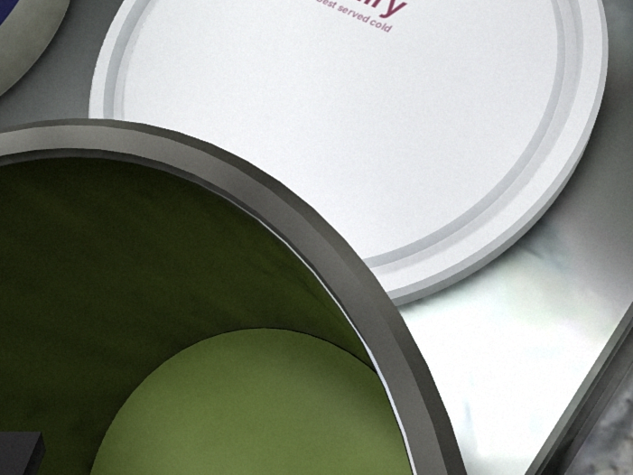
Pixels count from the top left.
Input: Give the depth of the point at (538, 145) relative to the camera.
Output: 302 mm
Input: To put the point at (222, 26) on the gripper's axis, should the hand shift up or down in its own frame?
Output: down
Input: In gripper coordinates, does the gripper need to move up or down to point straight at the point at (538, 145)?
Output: down
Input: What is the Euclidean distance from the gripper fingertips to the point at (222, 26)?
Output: 318 mm
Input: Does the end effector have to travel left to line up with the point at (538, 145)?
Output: nope
